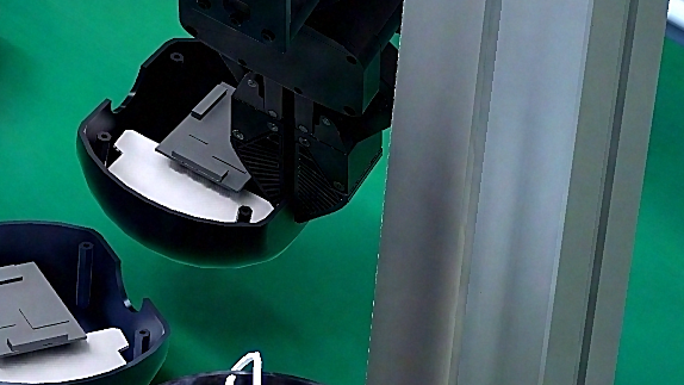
Could you tell me how far apart the surface at (367,66) and the surface at (331,94) really are?
=> 0.03 meters
Could you tell me how far apart the surface at (22,335) and the surface at (263,25) really are?
=> 0.21 meters
Could you tell me how far apart the surface at (49,196) and the surface at (219,123) really are?
=> 0.11 meters
From where the camera stands, is the surface at (331,94) or the surface at (49,196) closer?
=> the surface at (331,94)
Would you say the surface at (219,123) lies more than 0.9 meters from where the camera is?
=> yes
